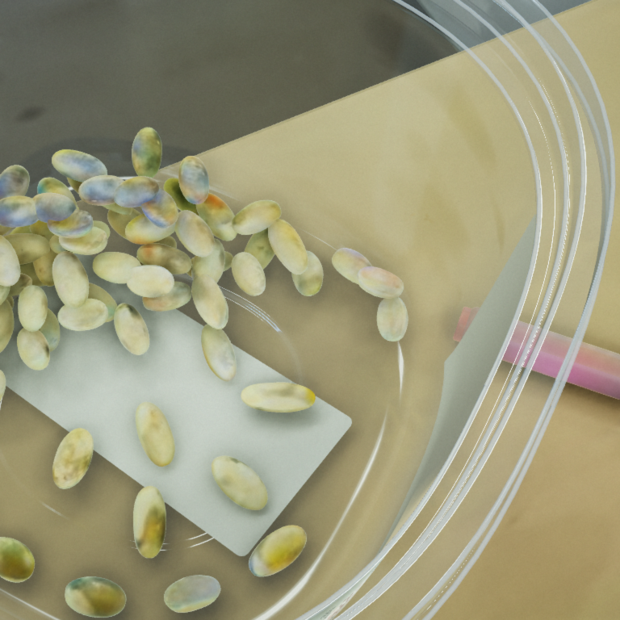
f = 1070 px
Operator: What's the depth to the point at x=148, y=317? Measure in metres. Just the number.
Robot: 0.304
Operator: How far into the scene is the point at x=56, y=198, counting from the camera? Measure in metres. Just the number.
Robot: 0.293
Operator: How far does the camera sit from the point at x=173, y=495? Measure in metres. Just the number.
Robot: 0.280
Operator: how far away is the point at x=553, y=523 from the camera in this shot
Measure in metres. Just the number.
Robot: 0.283
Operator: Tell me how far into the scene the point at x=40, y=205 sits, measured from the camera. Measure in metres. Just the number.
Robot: 0.293
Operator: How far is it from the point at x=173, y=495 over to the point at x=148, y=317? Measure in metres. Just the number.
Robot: 0.053
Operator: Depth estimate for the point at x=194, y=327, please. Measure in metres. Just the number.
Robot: 0.303
